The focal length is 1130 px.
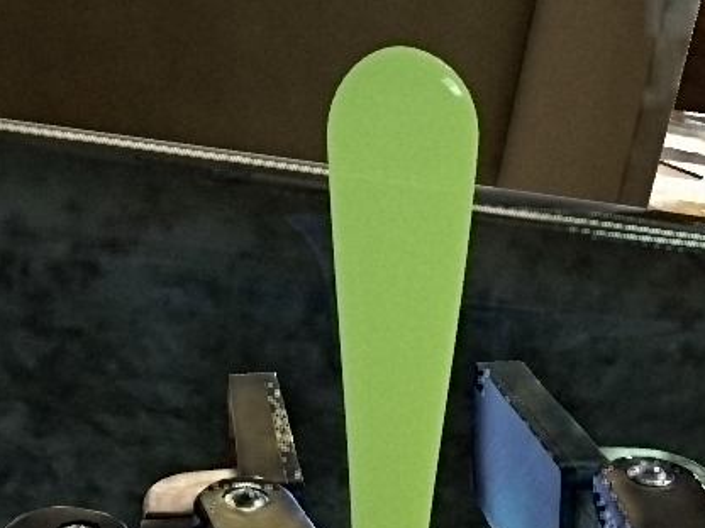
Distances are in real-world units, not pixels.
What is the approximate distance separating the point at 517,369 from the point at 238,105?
0.196 meters

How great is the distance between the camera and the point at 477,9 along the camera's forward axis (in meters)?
0.347

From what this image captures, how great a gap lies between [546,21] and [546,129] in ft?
0.115

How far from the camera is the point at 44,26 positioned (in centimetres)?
32.7

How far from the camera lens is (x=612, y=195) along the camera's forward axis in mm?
278

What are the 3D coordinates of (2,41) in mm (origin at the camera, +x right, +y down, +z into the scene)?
(-104, -67, 326)

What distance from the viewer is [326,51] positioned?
343mm

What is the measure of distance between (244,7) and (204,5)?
0.012 meters

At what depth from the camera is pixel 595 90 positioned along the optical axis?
0.296m

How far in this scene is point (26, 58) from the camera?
328 mm

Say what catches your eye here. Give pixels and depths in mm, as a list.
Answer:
- green plastic knife [383,244]: 164 mm

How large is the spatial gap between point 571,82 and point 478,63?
4.6 cm

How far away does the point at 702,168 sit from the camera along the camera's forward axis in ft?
1.749

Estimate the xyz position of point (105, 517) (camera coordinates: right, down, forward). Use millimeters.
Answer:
(-26, 27, 118)

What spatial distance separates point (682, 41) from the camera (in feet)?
0.878
